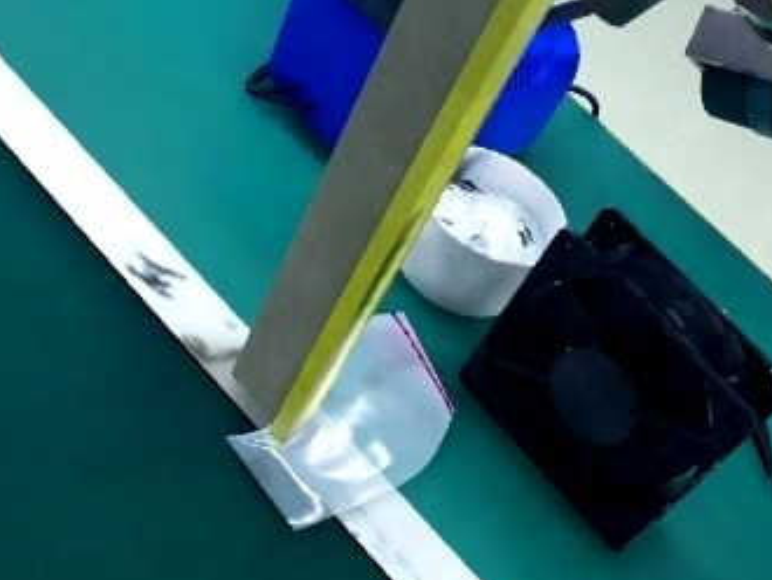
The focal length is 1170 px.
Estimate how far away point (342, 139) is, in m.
0.450
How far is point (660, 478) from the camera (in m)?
0.572
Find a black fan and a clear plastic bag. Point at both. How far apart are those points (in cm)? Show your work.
Black fan: at (611, 340), depth ≈ 55.6 cm
Clear plastic bag: at (309, 475), depth ≈ 53.6 cm
Gap across the image ≈ 15.5 cm
Depth gap = 55.6 - 53.6 = 2.0 cm
Total distance = √(gap across the image² + depth gap²) = √(15.5² + 2.0²) = 15.6 cm
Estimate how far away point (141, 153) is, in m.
0.637
